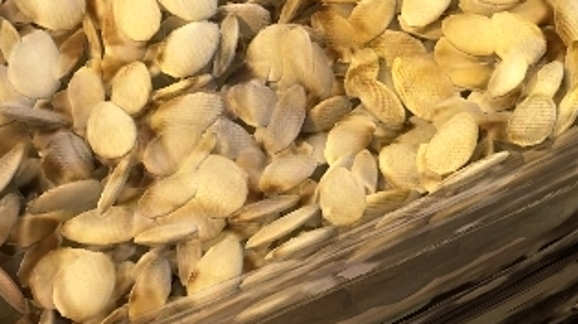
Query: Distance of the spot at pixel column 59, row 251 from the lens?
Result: Roughly 25.1cm
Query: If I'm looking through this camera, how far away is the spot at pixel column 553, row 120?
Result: Roughly 24.2cm
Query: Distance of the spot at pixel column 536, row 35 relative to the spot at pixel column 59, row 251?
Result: Roughly 11.3cm
